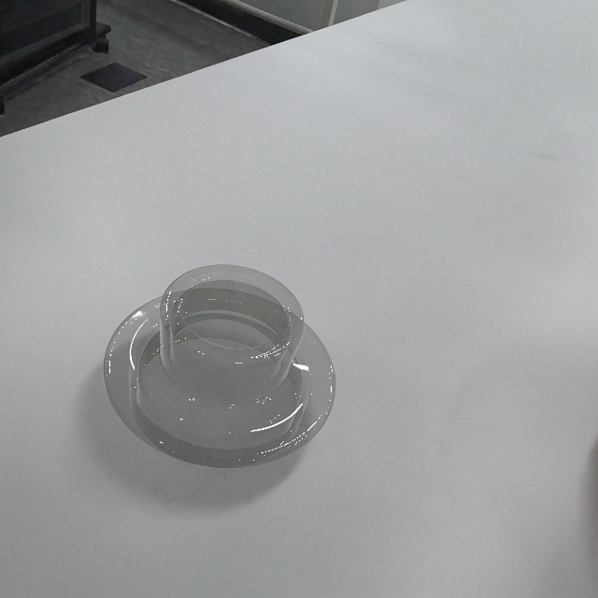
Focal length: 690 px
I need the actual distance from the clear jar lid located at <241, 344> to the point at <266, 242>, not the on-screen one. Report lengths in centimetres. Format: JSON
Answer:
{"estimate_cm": 15.0}
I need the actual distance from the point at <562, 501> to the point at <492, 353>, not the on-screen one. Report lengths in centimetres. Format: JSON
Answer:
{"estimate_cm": 8.9}
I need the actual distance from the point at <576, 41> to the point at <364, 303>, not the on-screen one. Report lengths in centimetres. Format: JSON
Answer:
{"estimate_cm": 61.5}
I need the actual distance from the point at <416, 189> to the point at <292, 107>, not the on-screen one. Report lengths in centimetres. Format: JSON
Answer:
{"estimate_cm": 12.7}
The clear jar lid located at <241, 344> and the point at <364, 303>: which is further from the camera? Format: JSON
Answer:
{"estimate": "point at <364, 303>"}
